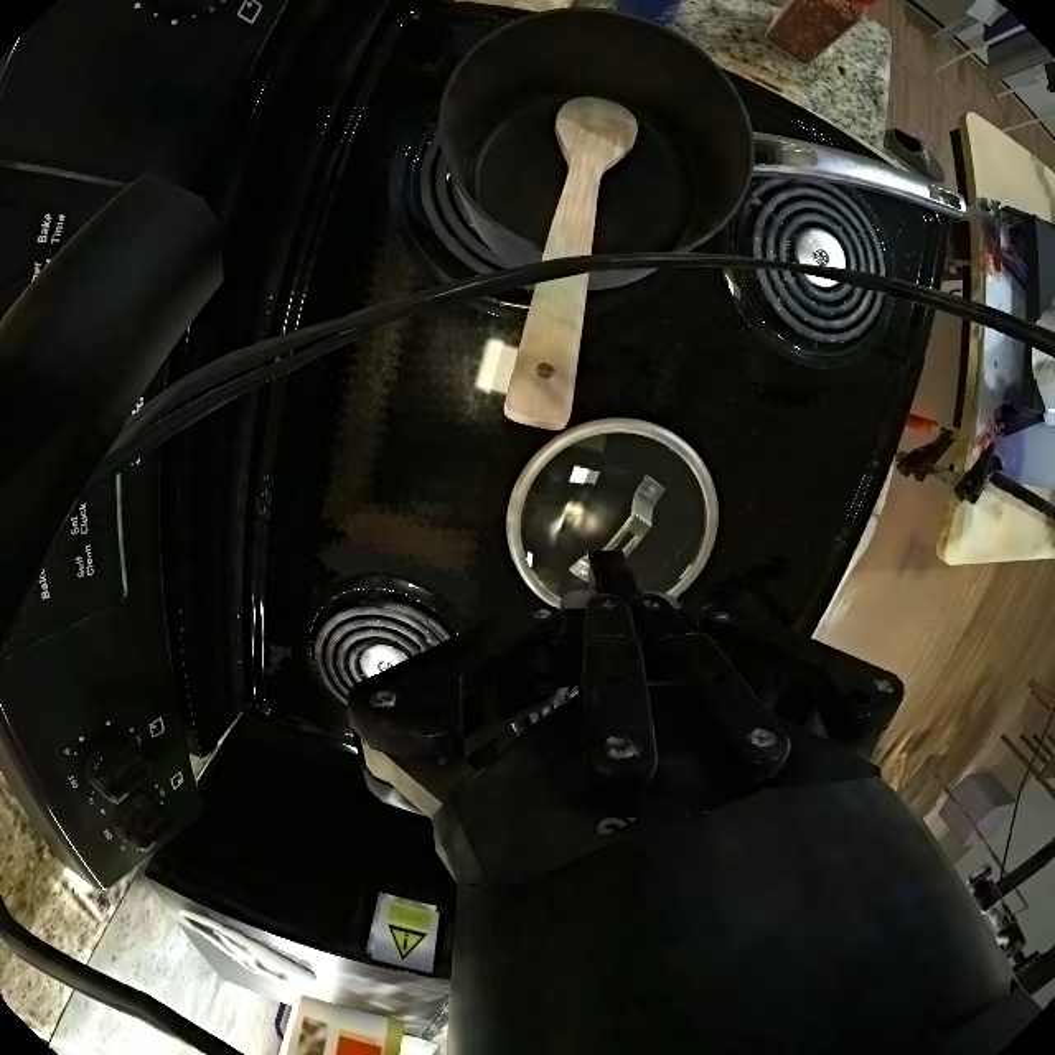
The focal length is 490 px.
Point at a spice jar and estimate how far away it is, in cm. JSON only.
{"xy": [785, 42], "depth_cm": 26.2}
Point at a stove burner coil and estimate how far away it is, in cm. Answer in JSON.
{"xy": [381, 650], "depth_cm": 43.1}
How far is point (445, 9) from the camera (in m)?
0.24
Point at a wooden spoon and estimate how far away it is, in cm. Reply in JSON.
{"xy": [561, 320], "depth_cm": 19.5}
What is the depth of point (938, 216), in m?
0.28
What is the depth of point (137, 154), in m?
0.13
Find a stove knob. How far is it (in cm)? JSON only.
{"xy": [104, 768], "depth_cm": 20.9}
